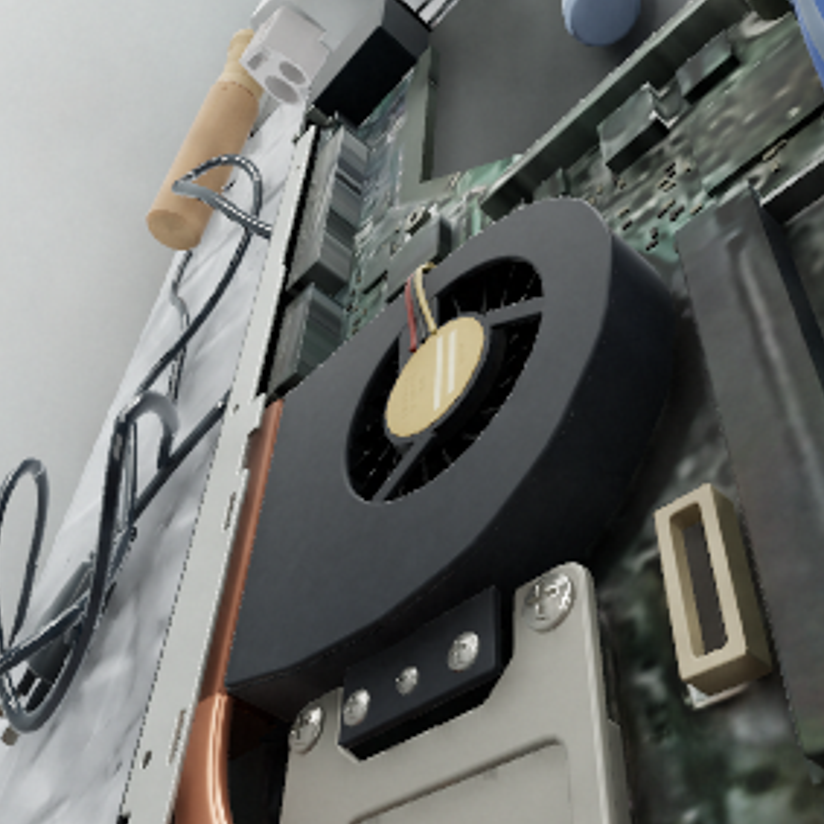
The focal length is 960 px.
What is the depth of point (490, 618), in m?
0.095
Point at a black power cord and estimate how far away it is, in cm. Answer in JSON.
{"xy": [56, 624], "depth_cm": 19.3}
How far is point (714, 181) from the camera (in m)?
0.116
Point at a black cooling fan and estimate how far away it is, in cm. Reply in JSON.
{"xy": [368, 557], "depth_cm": 11.2}
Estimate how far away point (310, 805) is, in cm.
10.7
